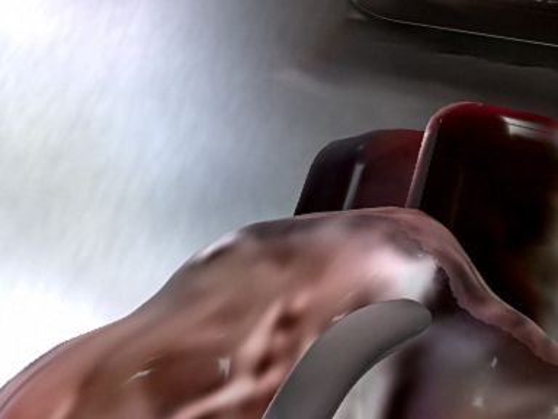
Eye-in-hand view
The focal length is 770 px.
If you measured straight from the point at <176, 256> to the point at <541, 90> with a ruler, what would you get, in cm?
Approximately 19.7 centimetres

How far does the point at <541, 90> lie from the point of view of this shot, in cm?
Approximately 38.5 centimetres

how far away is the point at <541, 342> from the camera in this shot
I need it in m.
Approximately 0.160 metres

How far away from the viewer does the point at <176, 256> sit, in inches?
Approximately 13.2 inches

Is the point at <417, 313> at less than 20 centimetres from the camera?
Yes

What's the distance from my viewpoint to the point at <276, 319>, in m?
Approximately 0.153 metres

